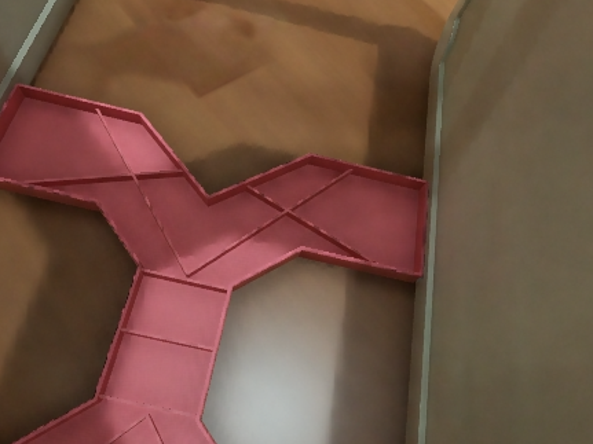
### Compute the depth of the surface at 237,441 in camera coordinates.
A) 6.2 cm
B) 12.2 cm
B) 12.2 cm

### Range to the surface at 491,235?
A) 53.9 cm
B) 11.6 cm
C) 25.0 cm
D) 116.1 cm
B) 11.6 cm

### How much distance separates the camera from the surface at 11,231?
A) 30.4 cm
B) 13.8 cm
B) 13.8 cm

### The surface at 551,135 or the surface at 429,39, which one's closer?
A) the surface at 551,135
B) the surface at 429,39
A) the surface at 551,135

